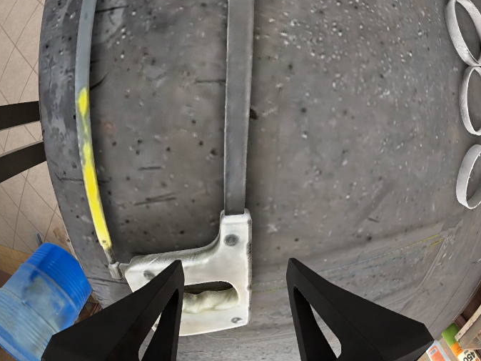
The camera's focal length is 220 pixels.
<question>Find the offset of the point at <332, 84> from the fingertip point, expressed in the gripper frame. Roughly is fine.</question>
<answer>Right: 3 inches; up: 4 inches; forward: 2 inches.</answer>
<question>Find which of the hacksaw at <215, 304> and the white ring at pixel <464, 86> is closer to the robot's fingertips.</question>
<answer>The hacksaw.</answer>
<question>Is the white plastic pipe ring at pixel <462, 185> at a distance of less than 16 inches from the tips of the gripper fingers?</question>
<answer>Yes.</answer>
